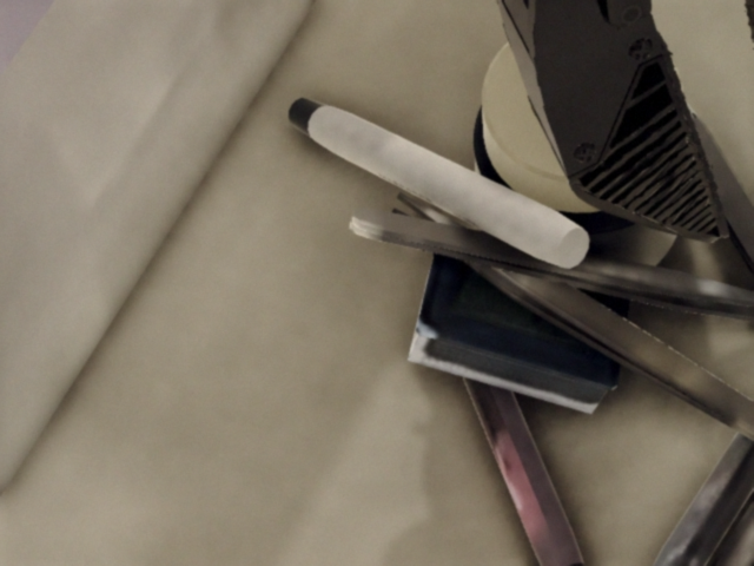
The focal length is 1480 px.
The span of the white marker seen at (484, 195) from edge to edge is one centimetre.
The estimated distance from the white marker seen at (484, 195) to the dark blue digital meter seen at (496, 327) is three centimetres.
